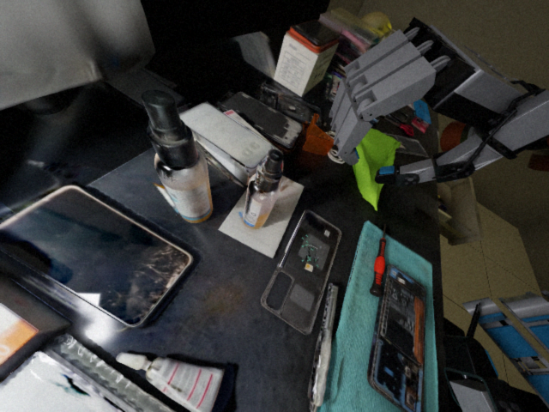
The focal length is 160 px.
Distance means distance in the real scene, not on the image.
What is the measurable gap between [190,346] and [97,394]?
6.4cm

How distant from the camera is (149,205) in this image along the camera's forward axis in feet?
0.682

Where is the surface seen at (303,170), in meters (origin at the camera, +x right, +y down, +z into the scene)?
(0.056, -0.069, 0.313)

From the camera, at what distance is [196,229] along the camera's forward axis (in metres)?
0.210

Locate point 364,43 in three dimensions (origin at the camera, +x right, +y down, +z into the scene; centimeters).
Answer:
(29.8, -53.6, 53.1)

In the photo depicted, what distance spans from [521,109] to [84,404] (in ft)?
1.459

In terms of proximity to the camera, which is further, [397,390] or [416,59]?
[397,390]

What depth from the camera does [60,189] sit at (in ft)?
0.585

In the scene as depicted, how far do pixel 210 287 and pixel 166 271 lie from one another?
0.050m

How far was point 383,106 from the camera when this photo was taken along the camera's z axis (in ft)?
0.553

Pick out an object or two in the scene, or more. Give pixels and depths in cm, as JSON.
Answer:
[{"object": "white glue tube", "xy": [183, 376], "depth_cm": 13.5}, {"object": "cracked phone", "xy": [79, 227], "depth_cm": 16.7}, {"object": "open black phone", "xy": [407, 307], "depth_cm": 23.0}]

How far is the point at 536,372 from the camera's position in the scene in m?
0.168

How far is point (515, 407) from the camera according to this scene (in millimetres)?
115

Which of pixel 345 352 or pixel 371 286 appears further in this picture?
pixel 371 286

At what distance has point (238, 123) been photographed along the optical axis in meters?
0.271

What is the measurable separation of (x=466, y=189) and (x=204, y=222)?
3.857 feet

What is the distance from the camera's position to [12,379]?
11.4 centimetres

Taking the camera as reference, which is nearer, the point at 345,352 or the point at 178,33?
the point at 345,352
